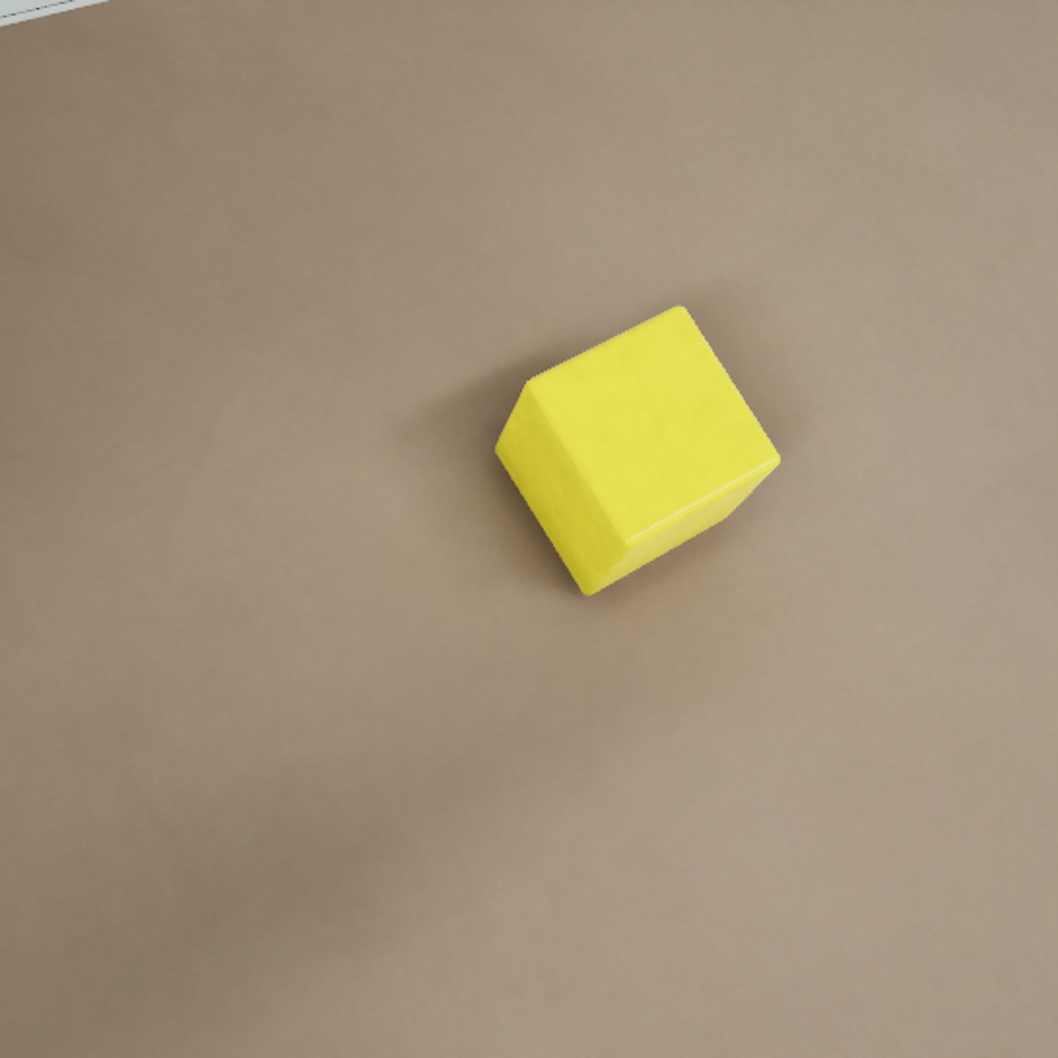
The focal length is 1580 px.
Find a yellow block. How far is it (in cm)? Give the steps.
Location: (653, 396)
Endpoints: (531, 508), (733, 383)
Span in the image = sqrt((733 - 531)^2 + (508 - 383)^2) = 238 px
Real span ≈ 6.6 cm
Depth = focal length * real span / span in the image = 1580 * 6.6 / 238 = 43.8 cm
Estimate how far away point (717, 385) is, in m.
0.409
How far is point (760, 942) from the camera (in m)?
0.423
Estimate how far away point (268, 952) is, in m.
0.389
